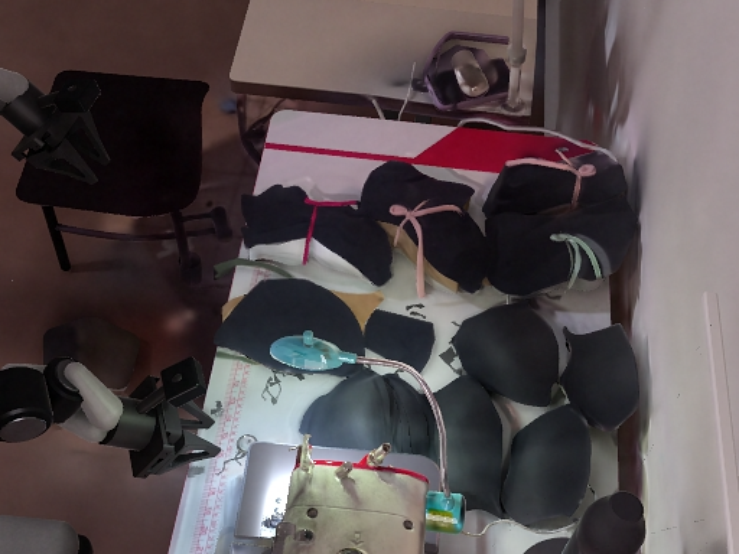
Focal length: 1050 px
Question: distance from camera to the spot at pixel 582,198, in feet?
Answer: 4.9

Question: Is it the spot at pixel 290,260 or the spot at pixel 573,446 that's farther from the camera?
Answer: spot at pixel 290,260

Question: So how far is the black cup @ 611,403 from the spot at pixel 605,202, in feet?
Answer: 1.1

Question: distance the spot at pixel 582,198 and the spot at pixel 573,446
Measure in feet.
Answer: 1.3

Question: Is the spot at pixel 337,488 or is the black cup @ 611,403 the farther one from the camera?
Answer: black cup @ 611,403

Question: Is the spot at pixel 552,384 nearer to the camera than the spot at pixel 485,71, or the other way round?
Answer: spot at pixel 552,384

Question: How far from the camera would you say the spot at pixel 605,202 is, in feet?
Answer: 5.0

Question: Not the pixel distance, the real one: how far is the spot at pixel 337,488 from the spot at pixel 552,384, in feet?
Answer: 1.4

